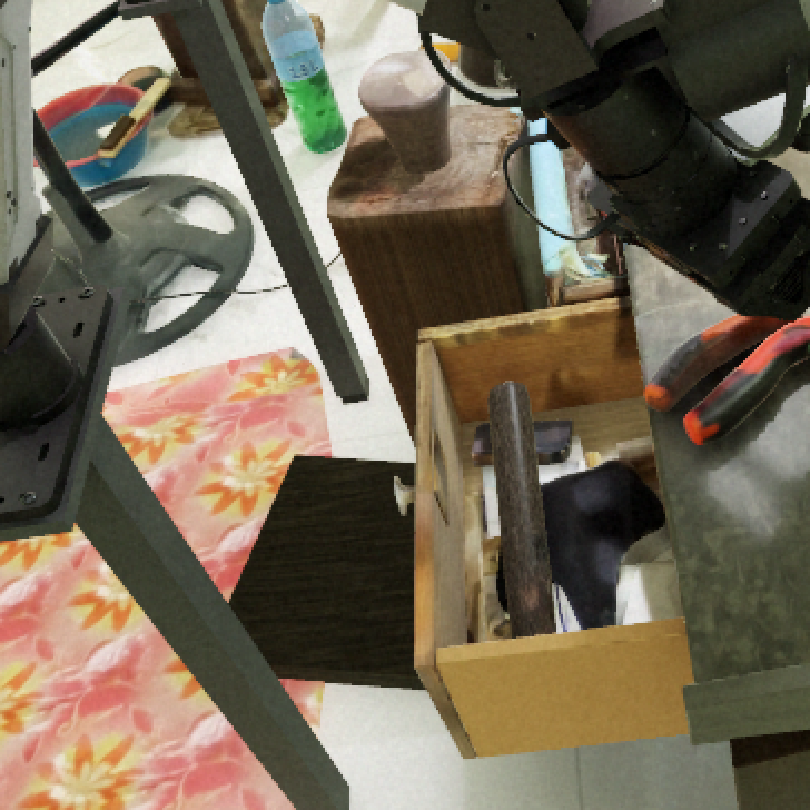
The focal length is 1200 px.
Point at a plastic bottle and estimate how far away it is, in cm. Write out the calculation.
Location: (285, 23)
Opposite edges: (279, 4), (328, 150)
Span in the image = sqrt((328 - 279)**2 + (150 - 4)**2) = 154 px
Actual span ~ 26.5 cm
Depth = focal length * actual span / span in the image = 1200 * 26.5 / 154 = 206.5 cm
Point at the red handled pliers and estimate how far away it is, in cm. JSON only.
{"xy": [670, 374], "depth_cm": 70.9}
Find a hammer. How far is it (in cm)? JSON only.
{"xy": [535, 613], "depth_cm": 73.1}
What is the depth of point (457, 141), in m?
1.038
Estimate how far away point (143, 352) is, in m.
1.868
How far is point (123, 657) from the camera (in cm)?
149.8
